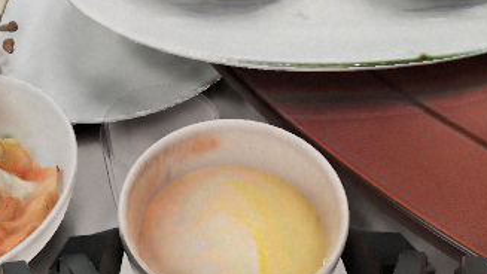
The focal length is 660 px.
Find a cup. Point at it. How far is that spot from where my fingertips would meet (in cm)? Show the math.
Where the fingertips would meet: pixel (229, 230), depth ≈ 23.3 cm
Cup: pixel (224, 222), depth ≈ 23.0 cm
Ahead = object depth − fingertip depth = 23.0 − 23.3 = -0.3 cm
Right of the fingertips ≈ -0.2 cm
Down from the fingertips ≈ -0.3 cm
Total distance = √(ahead² + right² + down²) = √((-0.3)² + (-0.2)² + (-0.3)²) = 0.5 cm
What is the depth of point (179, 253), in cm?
22.2
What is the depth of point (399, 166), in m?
0.305
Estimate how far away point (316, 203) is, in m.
0.230
